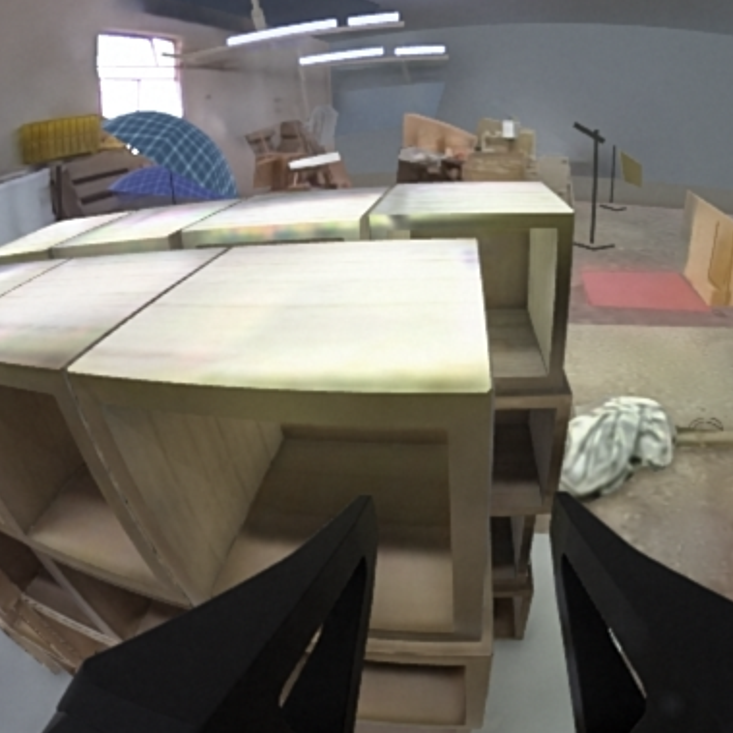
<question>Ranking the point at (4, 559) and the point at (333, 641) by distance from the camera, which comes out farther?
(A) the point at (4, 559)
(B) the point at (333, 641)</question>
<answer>(A) the point at (4, 559)</answer>
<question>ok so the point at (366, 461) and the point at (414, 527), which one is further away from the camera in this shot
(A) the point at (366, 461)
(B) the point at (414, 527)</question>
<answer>(A) the point at (366, 461)</answer>
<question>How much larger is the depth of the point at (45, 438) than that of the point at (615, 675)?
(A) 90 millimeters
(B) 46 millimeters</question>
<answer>(A) 90 millimeters</answer>
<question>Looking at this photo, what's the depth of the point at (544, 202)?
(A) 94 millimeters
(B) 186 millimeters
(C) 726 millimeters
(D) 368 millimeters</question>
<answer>(B) 186 millimeters</answer>
